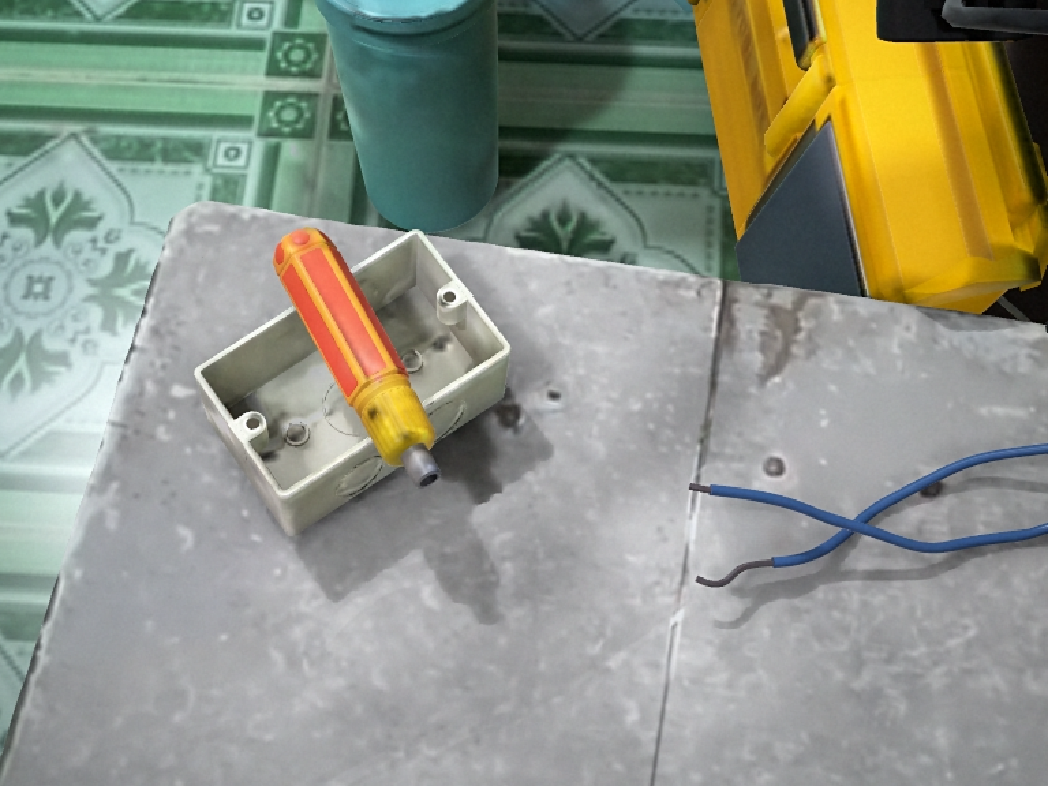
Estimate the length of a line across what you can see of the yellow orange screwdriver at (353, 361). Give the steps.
Actual span ≈ 2.3 cm
Edges: (331, 374), (390, 342)
Apparent span = √((390 - 331)² + (374 - 342)²) = 67 px
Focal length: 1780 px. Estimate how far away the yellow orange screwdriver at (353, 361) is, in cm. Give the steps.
Depth = focal length · actual span / apparent span = 1780 · 2.3 / 67 = 61.1 cm
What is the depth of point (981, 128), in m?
0.734
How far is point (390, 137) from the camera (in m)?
0.942
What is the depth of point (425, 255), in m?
0.669
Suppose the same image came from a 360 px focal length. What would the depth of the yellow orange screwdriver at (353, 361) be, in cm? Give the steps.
Depth = focal length · actual span / apparent span = 360 · 2.3 / 67 = 12.4 cm
